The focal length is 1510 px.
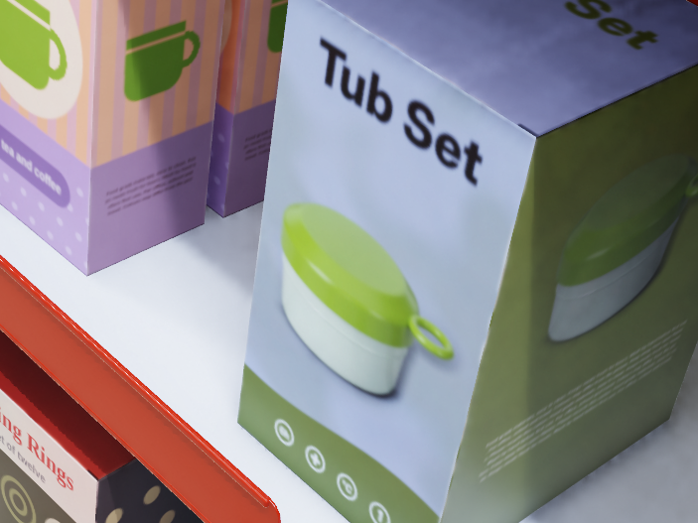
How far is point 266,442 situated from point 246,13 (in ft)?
0.802

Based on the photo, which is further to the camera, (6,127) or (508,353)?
(6,127)

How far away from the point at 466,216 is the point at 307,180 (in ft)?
0.319

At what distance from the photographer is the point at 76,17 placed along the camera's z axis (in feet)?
2.579

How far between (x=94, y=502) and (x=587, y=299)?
0.335 m

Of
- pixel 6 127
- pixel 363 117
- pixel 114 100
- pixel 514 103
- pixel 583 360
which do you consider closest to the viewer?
pixel 514 103

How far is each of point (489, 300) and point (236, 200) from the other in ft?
1.148

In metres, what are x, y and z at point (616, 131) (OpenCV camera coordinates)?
(0.108, -0.053, 0.610)

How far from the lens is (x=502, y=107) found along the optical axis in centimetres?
58.1

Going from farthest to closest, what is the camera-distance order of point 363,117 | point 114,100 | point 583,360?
1. point 114,100
2. point 583,360
3. point 363,117

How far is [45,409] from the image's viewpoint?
0.892 meters

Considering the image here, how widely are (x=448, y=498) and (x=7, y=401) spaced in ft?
1.071

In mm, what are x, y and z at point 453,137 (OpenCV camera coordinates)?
(41, -49, 600)

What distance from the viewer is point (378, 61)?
2.023 ft

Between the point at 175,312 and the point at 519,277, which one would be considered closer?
the point at 519,277

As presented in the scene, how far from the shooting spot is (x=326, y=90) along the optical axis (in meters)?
0.648

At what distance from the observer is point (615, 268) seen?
0.684 metres

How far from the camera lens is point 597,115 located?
0.592 meters

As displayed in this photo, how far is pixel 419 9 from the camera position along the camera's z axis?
635mm

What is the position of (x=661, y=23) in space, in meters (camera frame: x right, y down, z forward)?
(0.135, -0.103, 0.654)

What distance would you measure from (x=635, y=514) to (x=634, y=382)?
0.229 ft

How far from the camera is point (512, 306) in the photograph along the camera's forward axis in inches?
24.77

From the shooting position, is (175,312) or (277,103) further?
(175,312)
